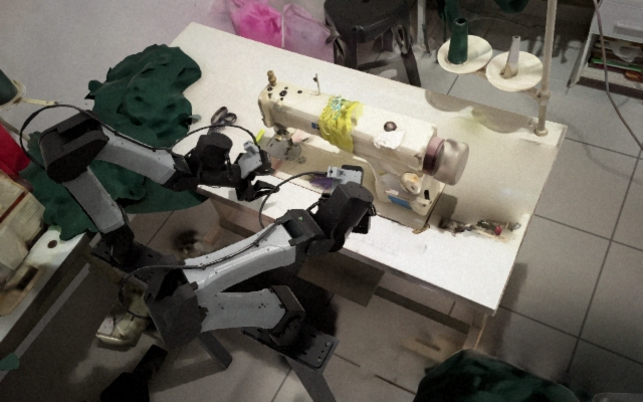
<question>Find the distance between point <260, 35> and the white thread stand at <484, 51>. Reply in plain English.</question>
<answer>Best guess: 1.32 m.</answer>
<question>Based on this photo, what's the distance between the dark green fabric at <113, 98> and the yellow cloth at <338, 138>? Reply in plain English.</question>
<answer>Straight line: 0.71 m.</answer>
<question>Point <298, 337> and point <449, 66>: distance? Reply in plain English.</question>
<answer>Estimated: 0.76 m.</answer>
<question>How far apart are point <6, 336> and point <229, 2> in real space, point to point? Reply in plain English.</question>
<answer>It comes to 1.72 m.</answer>
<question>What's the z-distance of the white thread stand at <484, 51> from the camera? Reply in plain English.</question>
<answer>Somewhere near 1.40 m.</answer>
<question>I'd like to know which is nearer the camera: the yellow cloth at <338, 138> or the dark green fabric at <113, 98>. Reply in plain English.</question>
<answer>The nearer one is the yellow cloth.</answer>
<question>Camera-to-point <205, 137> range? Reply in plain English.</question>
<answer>Maybe 1.23 m.</answer>
